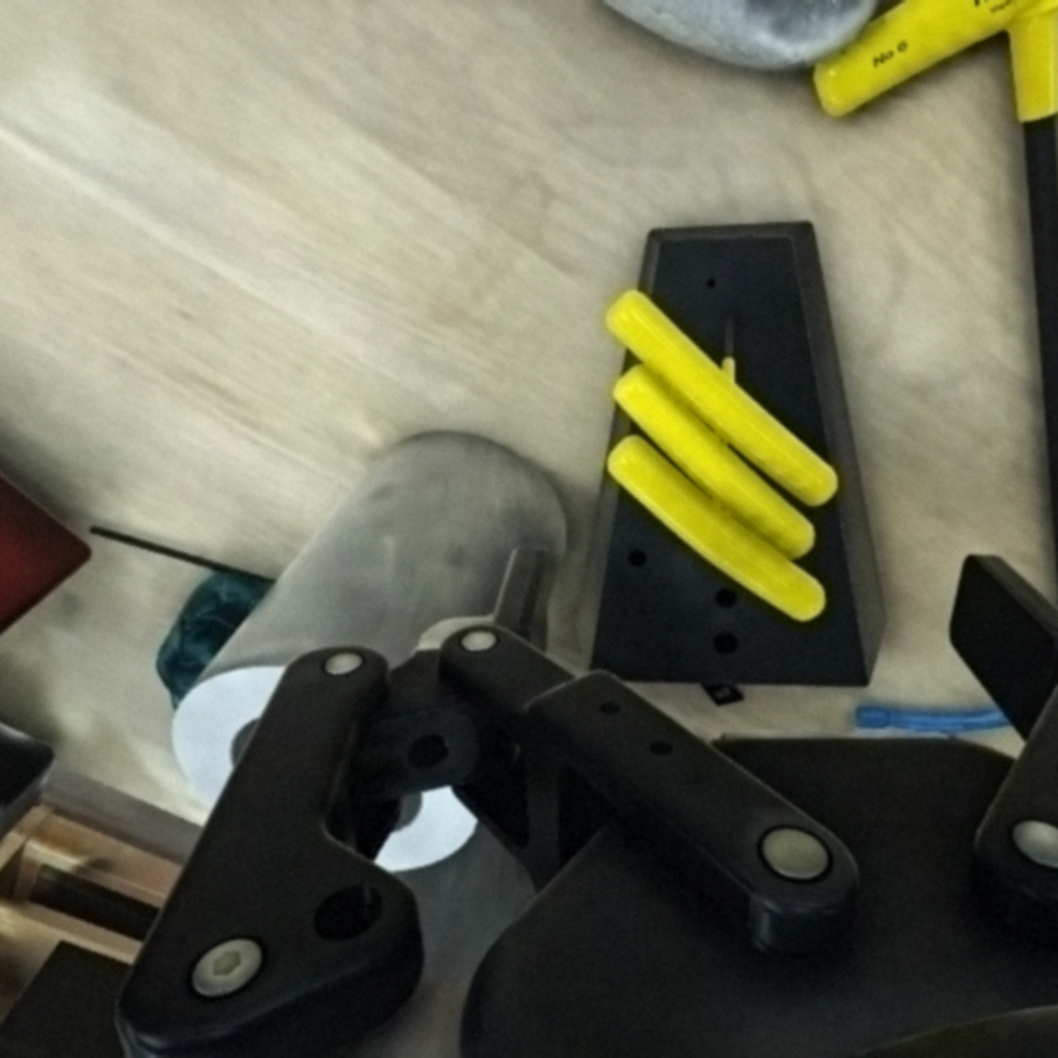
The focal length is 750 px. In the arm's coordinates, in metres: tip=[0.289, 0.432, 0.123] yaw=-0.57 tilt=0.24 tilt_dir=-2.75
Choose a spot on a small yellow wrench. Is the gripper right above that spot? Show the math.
Small yellow wrench: pixel (792, 585)
Spot straight below the gripper: (739, 476)
Offset right in the picture ≈ 0.018 m
Offset up in the picture ≈ -0.030 m
Picture right, in the arm's axes = (cos(yaw), sin(yaw)) = (cos(-0.57), sin(-0.57)) = (0.842, -0.540)
Picture up, in the arm's axes = (-sin(yaw), cos(yaw)) = (0.540, 0.842)
Move = offset right · picture right + offset up · picture up = 0.018 · (0.842, -0.540) + (-0.030) · (0.540, 0.842) = (-0.001, -0.035) m
Target = tip + move = (0.289, 0.432) + (-0.001, -0.035) = (0.288, 0.397) m
Length of the move = √((-0.001)² + (-0.035)²) = 0.035 m
Lined up (within 0.02 m)? 0.035 ≥ 0.02, so no
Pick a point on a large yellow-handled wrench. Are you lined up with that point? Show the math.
Large yellow-handled wrench: pixel (867, 68)
Spot straight below the gripper: (739, 476)
Offset right in the picture ≈ 0.030 m
Offset up in the picture ≈ 0.092 m
Picture right, in the arm's axes = (cos(yaw), sin(yaw)) = (cos(-0.57), sin(-0.57)) = (0.842, -0.540)
Picture up, in the arm's axes = (-sin(yaw), cos(yaw)) = (0.540, 0.842)
Move = offset right · picture right + offset up · picture up = 0.030 · (0.842, -0.540) + 0.092 · (0.540, 0.842) = (0.075, 0.061) m
Target = tip + move = (0.289, 0.432) + (0.075, 0.061) = (0.364, 0.493) m
Length of the move = √(0.075² + 0.061²) = 0.097 m
Lined up (within 0.02 m)? 0.097 ≥ 0.02, so no
